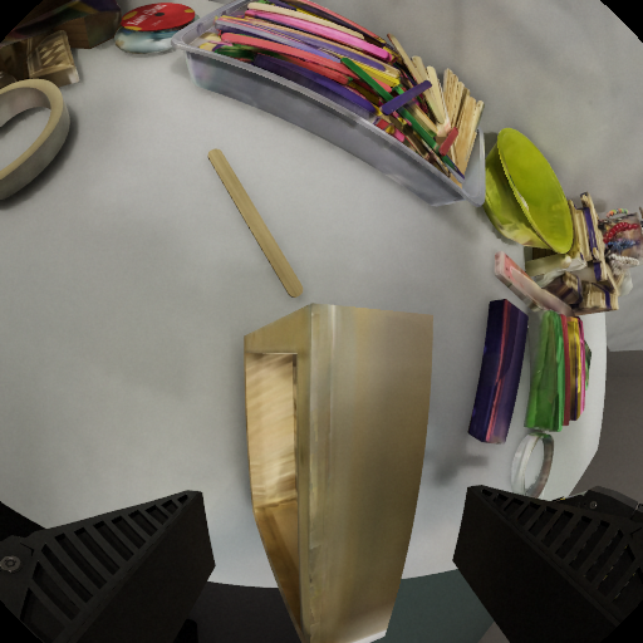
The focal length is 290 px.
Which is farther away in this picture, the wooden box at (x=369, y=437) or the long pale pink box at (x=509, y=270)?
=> the long pale pink box
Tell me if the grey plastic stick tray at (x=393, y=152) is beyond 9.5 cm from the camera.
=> yep
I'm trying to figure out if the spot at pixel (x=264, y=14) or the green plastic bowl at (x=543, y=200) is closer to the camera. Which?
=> the spot at pixel (x=264, y=14)
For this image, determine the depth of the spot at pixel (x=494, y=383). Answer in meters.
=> roughly 0.203 m
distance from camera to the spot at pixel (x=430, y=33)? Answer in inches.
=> roughly 6.2 in
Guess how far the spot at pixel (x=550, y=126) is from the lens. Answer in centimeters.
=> roughly 18.6 cm
